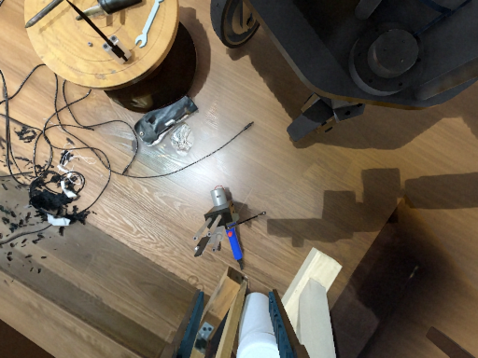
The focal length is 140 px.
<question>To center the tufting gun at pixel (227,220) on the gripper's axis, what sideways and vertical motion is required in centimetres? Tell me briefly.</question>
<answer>You'd go 2.5 centimetres left and 2.1 centimetres up.</answer>
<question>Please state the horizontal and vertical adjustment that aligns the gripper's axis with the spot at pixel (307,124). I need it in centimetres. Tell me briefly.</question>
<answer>The offset is 15.5 centimetres right and 23.8 centimetres up.</answer>
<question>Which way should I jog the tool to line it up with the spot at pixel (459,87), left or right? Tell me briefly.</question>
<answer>Pretty sure it's right.</answer>
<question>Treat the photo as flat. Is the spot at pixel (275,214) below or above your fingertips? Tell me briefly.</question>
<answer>The spot at pixel (275,214) appears above the fingertips in the photo.</answer>
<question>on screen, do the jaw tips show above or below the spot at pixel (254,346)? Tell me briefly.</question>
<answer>In the photo, the jaw tips are above the spot at pixel (254,346).</answer>
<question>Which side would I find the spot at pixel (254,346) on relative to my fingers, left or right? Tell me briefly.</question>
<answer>From what I can see, right.</answer>
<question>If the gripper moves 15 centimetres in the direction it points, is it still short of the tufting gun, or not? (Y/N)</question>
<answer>Y</answer>
